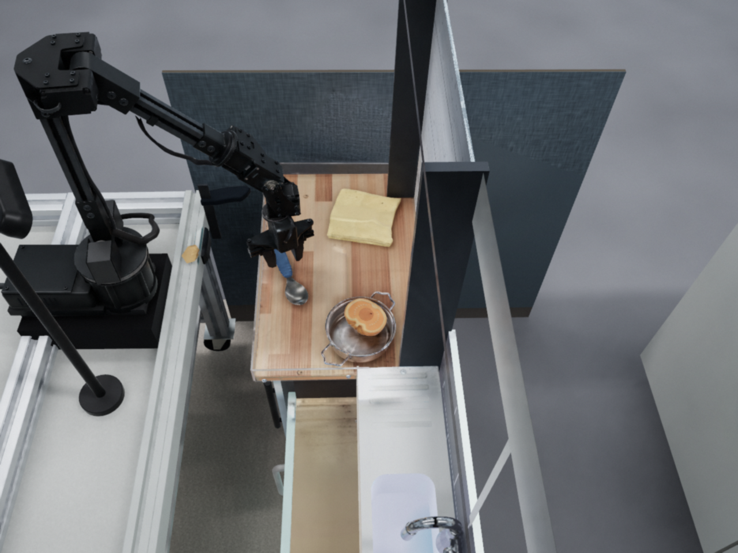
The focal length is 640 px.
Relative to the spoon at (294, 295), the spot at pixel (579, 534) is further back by 0.30m.
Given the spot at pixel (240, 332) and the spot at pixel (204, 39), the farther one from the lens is the spot at pixel (204, 39).
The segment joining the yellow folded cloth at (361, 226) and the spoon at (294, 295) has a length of 0.16m.
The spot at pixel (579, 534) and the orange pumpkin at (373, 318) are 0.70m apart.
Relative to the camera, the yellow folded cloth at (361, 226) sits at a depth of 1.03m.
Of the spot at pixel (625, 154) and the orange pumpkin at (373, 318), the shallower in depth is the orange pumpkin at (373, 318).
